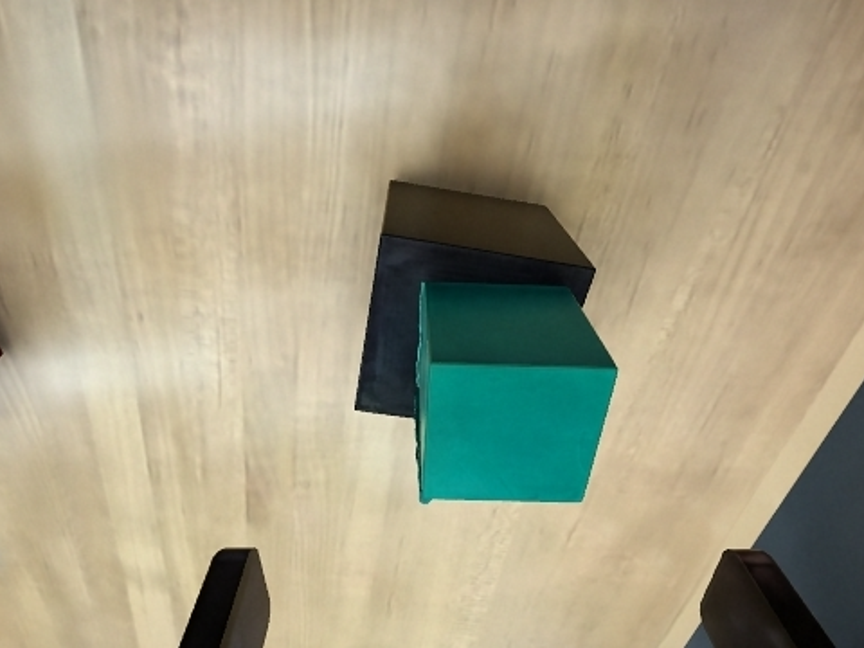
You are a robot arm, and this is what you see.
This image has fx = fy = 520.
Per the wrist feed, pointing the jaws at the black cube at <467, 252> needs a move up.
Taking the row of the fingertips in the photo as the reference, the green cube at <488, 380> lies above it.
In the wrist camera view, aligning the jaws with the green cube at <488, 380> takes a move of 0.3 cm to the right and 2.0 cm up.
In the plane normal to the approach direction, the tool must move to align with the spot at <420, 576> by 0.9 cm to the left and 21.3 cm down.
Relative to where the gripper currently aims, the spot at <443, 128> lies 0.2 cm to the left and 5.8 cm up.
